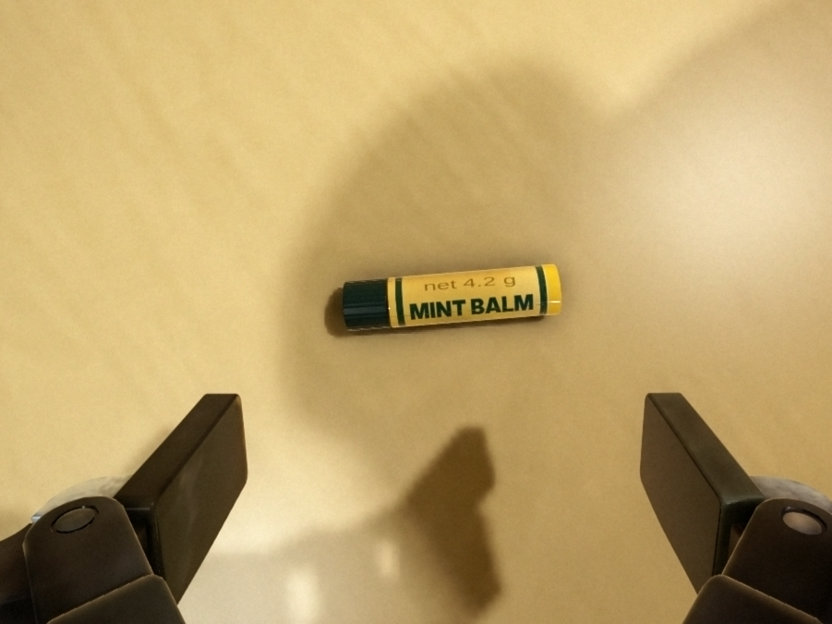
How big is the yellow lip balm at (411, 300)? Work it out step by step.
Actual size: about 5.2 cm
Edges: (342, 306), (512, 292)
Size in pixels = sqrt((512 - 342)^2 + (306 - 292)^2) = 171 px
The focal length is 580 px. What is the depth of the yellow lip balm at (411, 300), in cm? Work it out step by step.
Distance = focal length * actual size / size in pixels = 580 * 5.2 / 171 = 17.6 cm
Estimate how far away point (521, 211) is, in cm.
19.9
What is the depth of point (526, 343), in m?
0.194
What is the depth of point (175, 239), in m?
0.198
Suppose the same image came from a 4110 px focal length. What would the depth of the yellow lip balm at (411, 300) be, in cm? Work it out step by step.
Distance = focal length * actual size / size in pixels = 4110 * 5.2 / 171 = 125.0 cm
